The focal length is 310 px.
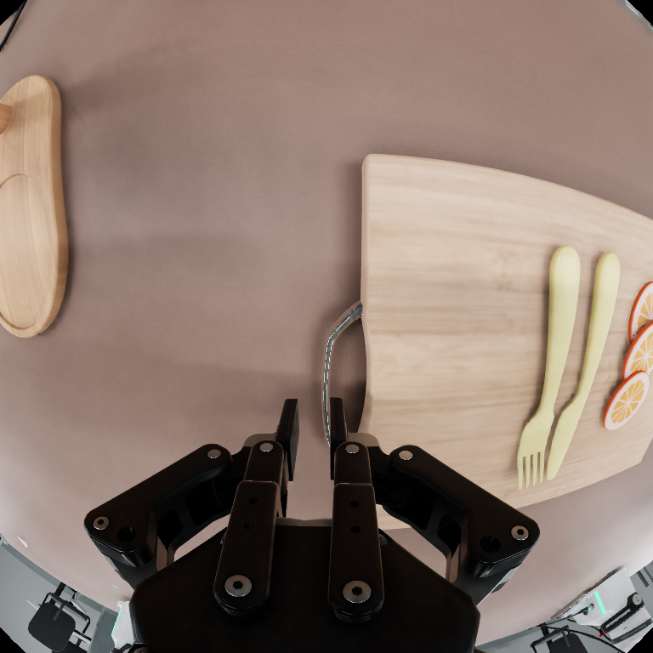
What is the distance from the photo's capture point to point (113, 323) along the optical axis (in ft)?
0.539

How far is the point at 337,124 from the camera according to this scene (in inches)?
5.20

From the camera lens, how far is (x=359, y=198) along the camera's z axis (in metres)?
0.144

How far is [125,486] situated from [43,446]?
0.379 feet

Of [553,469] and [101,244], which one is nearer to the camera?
[101,244]

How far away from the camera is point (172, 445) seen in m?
0.190

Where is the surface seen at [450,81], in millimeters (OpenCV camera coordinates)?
(68, -136, 121)

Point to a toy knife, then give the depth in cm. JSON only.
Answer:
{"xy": [595, 347], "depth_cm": 13.6}

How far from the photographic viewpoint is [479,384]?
0.151 m

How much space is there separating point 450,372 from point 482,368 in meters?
0.019

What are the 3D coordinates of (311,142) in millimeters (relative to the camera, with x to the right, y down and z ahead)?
(-7, -93, 135)

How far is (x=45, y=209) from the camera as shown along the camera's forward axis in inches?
5.18

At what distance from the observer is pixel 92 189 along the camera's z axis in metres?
0.139

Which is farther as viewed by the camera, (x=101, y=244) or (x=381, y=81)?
(x=101, y=244)

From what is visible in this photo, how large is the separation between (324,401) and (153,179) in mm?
157

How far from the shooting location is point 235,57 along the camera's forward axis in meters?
0.118

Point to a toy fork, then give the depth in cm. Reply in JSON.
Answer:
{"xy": [562, 324], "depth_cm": 13.1}

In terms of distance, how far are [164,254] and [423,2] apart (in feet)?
0.725
